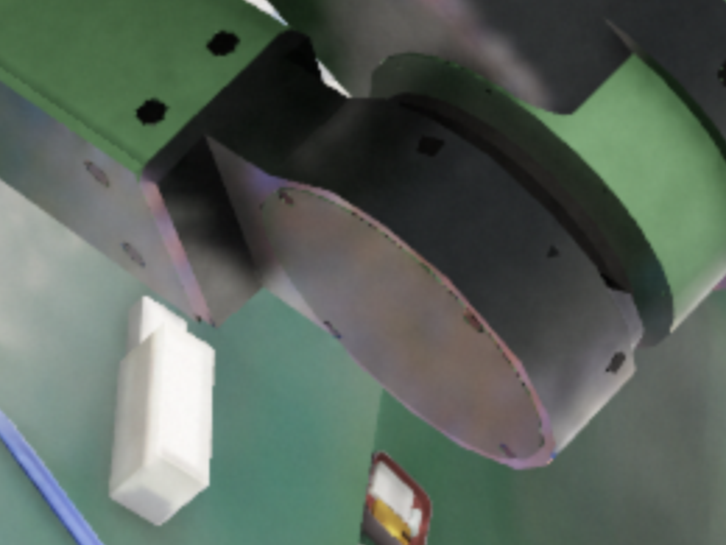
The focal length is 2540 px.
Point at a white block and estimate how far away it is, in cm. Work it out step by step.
Position in the image: (154, 448)
Edge pixels: (115, 408), (212, 415)
Size in pixels = √((212 − 115)² + (415 − 408)²) = 97 px
Physical size ≈ 4.0 cm
Depth = focal length × physical size / size in pixels = 2540 × 4.0 / 97 = 104.7 cm
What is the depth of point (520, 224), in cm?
37.0
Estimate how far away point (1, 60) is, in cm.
42.1
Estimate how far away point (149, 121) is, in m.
0.405
